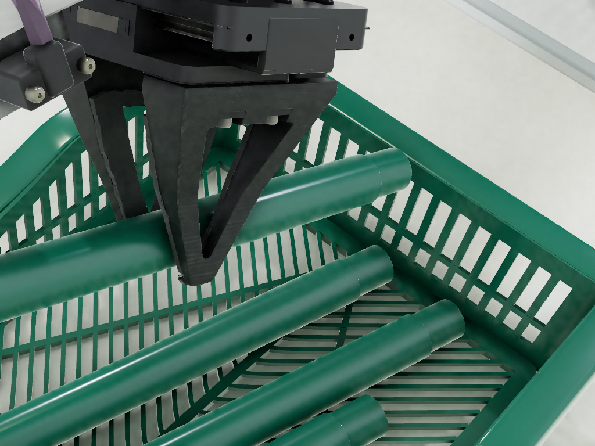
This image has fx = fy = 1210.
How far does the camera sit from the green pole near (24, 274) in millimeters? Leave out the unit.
375
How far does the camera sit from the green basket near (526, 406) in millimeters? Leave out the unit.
453
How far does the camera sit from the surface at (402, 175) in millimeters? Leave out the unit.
496
